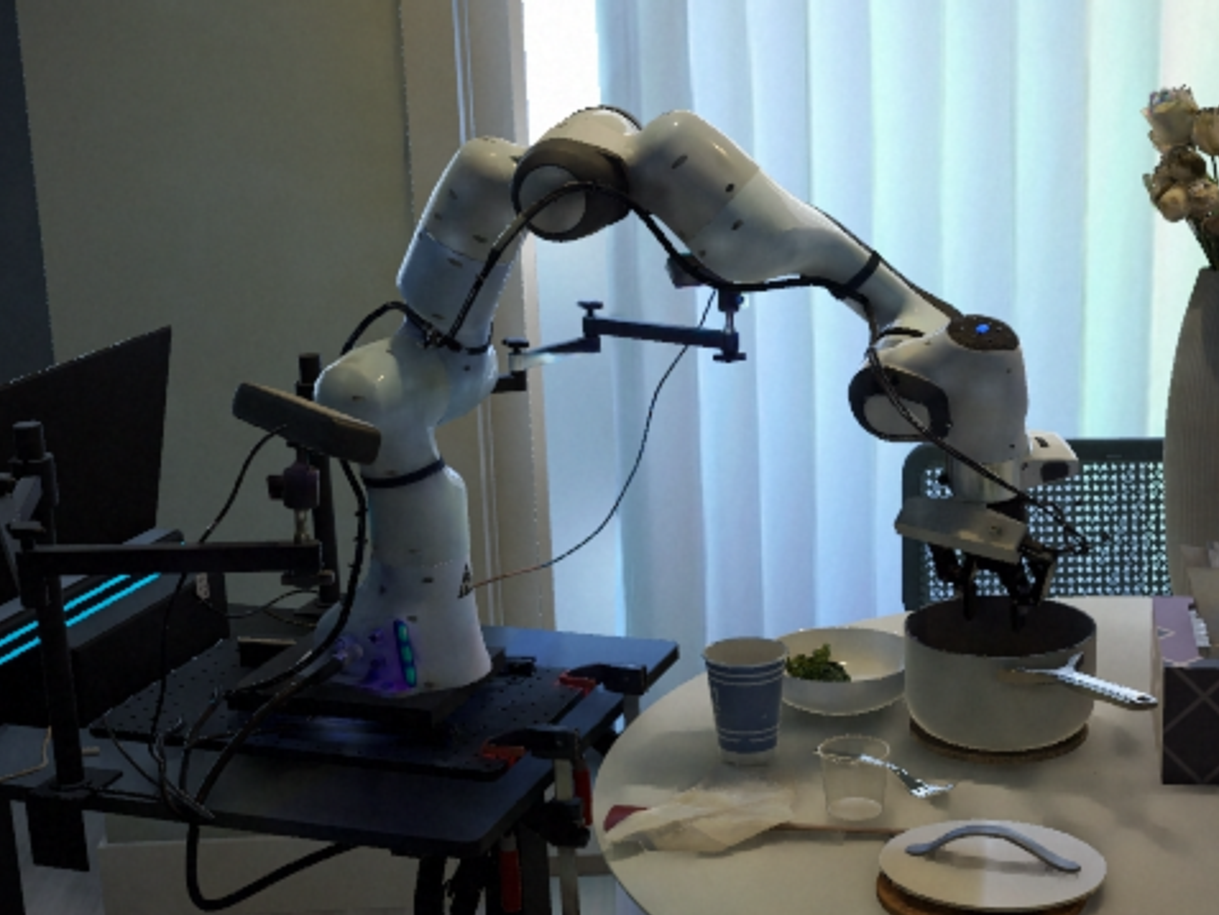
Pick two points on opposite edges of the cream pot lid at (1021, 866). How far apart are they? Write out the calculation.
True size ≈ 20.2 cm
Edge pixels: (879, 866), (1105, 866)
Apparent size = 1105 - 879 = 226 px
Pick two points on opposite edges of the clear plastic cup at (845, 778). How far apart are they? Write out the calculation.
True size ≈ 6.0 cm
Edge pixels: (823, 778), (886, 778)
Apparent size = 886 - 823 = 63 px
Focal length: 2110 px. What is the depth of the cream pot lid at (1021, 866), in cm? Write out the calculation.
Distance from the camera = focal length * true size / apparent size = 2110 * 20.2 / 226 = 188.6 cm
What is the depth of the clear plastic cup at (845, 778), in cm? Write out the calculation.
Distance from the camera = focal length * true size / apparent size = 2110 * 6.0 / 63 = 201.0 cm
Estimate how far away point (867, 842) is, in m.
2.000
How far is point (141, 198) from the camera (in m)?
3.316
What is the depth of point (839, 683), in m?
2.255
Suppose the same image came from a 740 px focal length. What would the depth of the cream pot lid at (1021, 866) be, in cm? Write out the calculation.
Distance from the camera = focal length * true size / apparent size = 740 * 20.2 / 226 = 66.1 cm
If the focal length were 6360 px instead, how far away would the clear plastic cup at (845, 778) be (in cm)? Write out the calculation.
Distance from the camera = focal length * true size / apparent size = 6360 * 6.0 / 63 = 605.7 cm
